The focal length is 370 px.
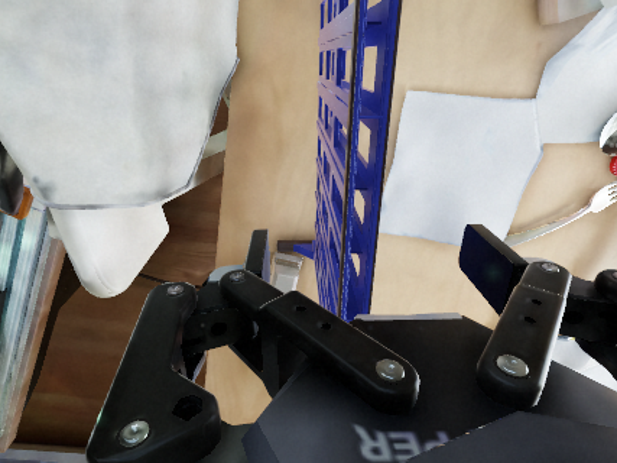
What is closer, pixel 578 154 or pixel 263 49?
pixel 263 49

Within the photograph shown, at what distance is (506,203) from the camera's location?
17.05 inches

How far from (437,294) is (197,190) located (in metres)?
0.900

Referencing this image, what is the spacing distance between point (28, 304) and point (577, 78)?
0.692 meters

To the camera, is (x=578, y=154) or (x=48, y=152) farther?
(x=578, y=154)

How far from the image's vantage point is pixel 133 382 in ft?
0.253

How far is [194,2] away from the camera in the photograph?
28.5cm

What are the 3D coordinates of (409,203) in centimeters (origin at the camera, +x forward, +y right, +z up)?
(43.0, 11.7, 3.3)

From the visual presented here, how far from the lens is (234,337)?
117 mm

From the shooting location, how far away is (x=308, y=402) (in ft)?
0.249

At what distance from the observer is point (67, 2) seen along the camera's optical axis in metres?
0.197

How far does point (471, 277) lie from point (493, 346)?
0.261 ft

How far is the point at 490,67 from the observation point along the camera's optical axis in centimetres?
37.5

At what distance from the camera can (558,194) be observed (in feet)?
1.442

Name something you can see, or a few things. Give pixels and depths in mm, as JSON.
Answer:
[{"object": "metal fork", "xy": [601, 196], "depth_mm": 437}, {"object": "napkin", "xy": [432, 168], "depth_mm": 412}, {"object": "blue grid rack", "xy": [337, 222], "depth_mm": 206}]

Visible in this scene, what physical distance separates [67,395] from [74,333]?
36.1 centimetres

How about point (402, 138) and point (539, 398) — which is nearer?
point (539, 398)

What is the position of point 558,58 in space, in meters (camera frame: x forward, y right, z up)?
(0.361, 0.240, 0.166)
